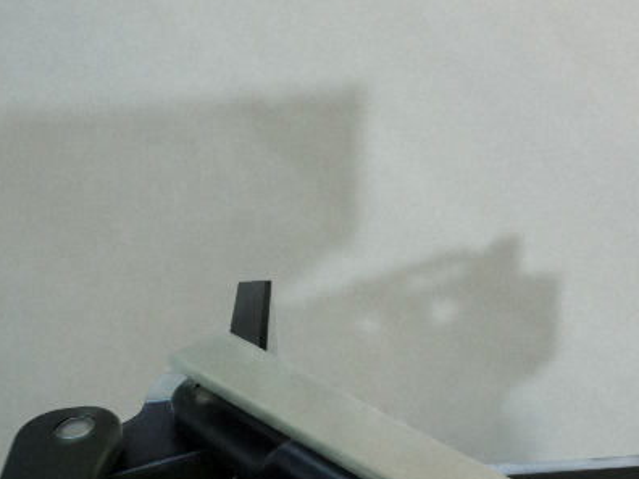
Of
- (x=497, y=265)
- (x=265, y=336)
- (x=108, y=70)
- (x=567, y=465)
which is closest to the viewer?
(x=567, y=465)

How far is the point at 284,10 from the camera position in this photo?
20.5 centimetres

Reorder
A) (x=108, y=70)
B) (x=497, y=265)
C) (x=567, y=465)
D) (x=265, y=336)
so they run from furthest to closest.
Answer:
(x=497, y=265)
(x=108, y=70)
(x=265, y=336)
(x=567, y=465)

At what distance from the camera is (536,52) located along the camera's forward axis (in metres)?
0.211

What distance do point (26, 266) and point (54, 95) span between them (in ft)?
0.169

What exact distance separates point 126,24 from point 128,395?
0.113m

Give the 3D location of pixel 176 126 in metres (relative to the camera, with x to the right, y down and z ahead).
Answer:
(-0.040, -0.031, 0.214)

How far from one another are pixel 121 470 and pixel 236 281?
0.129m

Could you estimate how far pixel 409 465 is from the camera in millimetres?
81

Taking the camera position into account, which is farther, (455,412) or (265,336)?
(455,412)

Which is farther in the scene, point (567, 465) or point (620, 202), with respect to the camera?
point (620, 202)

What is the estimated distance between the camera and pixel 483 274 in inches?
9.18

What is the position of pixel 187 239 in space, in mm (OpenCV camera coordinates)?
(-38, 0, 226)

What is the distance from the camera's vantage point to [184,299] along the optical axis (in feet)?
0.761

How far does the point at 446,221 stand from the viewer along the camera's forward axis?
0.227 meters

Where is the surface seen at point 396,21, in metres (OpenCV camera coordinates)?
(0.021, -0.059, 0.207)

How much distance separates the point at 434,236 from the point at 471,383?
52 millimetres

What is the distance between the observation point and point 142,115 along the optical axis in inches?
8.38

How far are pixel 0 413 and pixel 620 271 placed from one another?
197 mm

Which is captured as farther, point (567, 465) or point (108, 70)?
point (108, 70)

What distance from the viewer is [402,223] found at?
22.7 cm

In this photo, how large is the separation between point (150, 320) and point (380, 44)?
10.6cm

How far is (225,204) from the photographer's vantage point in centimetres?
22.2
